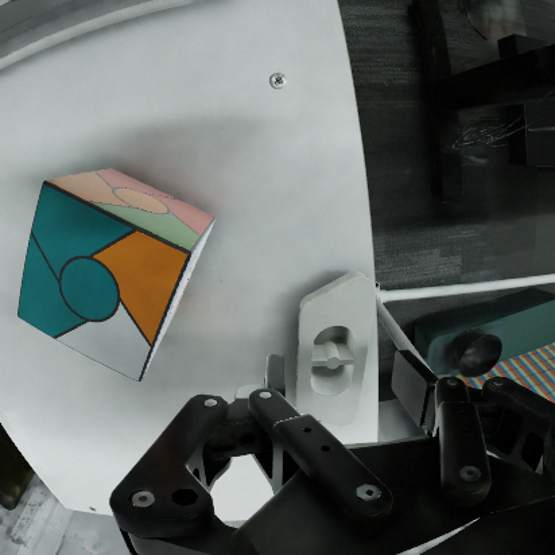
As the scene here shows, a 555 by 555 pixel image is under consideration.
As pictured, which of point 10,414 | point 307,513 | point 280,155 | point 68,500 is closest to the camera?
point 307,513

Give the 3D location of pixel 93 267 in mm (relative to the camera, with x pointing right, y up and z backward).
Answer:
(-60, 3, -103)

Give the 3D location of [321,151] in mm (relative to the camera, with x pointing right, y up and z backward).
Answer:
(20, 56, -148)

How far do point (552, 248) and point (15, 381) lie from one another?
148.5 cm

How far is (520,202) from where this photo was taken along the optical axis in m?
0.95

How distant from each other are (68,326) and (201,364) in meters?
0.09

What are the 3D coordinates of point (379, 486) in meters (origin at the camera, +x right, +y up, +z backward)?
(0.022, -0.046, -0.065)

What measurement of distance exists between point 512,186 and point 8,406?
4.220 feet

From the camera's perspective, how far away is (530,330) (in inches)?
36.56

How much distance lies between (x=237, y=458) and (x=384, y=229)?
869 millimetres

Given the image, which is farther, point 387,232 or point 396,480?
point 387,232

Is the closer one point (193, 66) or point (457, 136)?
point (193, 66)

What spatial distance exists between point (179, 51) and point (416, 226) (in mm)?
963

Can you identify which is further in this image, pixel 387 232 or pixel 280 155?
pixel 387 232

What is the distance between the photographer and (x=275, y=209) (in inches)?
6.17

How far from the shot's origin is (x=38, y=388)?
192 millimetres

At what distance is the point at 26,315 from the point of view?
0.11 m

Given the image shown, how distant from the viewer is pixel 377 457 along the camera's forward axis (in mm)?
84

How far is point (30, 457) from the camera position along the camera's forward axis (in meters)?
0.22

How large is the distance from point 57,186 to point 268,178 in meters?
0.09

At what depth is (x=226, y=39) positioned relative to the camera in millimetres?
127

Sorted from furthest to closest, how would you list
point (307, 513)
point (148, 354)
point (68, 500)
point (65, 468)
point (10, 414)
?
1. point (68, 500)
2. point (65, 468)
3. point (10, 414)
4. point (148, 354)
5. point (307, 513)

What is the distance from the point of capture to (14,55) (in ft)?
0.37
